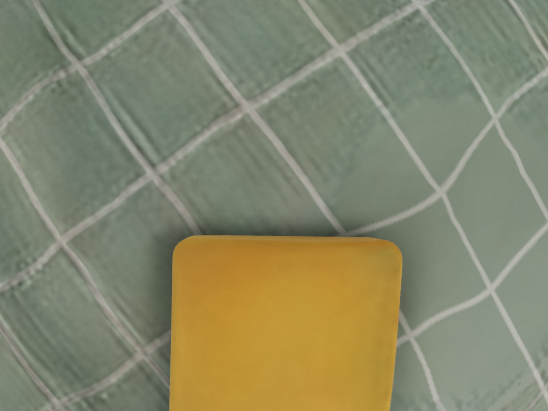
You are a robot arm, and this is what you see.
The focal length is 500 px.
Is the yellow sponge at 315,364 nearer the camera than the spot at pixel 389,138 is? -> Yes.
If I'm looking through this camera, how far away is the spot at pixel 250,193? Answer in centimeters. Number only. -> 16.6
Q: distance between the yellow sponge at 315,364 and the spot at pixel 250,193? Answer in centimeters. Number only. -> 6.1
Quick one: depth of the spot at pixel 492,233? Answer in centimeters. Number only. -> 17.2
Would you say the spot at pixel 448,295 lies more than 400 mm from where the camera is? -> No.
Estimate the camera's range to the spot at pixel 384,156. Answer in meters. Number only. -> 0.170
